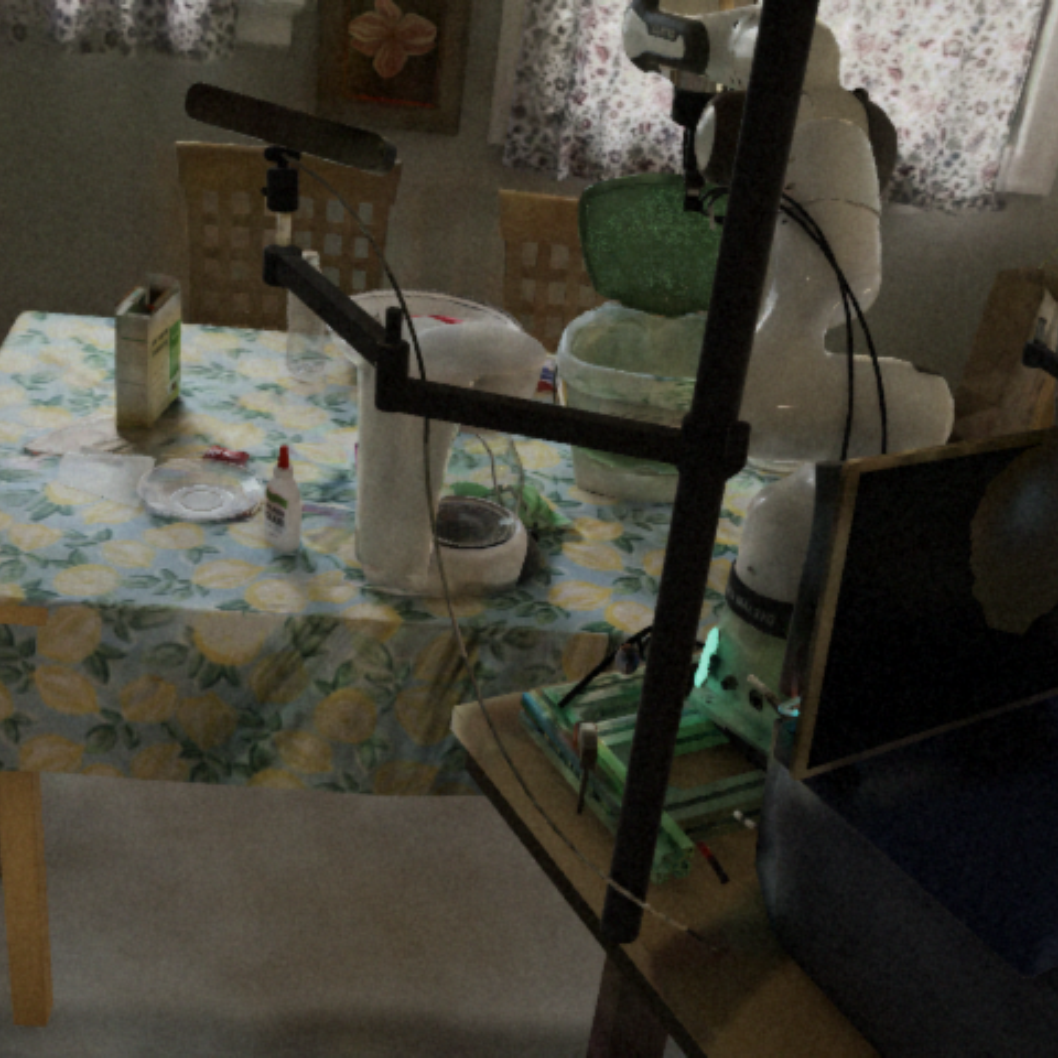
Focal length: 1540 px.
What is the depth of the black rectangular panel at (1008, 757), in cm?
110.8
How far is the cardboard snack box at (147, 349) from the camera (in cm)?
233.0
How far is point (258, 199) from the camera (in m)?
2.947
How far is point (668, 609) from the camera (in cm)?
116.4
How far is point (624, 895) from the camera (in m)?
1.300
